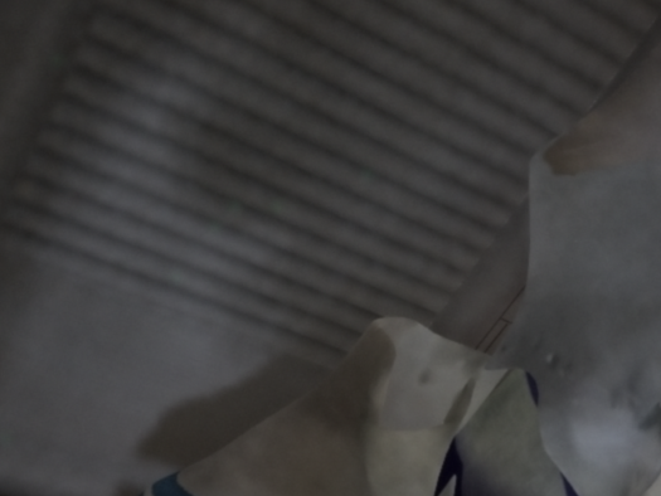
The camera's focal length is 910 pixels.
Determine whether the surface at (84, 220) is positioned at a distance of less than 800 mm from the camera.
yes

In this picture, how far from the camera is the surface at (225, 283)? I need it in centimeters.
37.0 cm

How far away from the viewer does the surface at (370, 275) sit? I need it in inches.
14.7 in

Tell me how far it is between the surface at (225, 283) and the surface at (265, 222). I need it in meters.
0.033 m

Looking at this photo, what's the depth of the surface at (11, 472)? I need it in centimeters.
40.5 cm

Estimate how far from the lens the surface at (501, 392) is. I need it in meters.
0.364 m

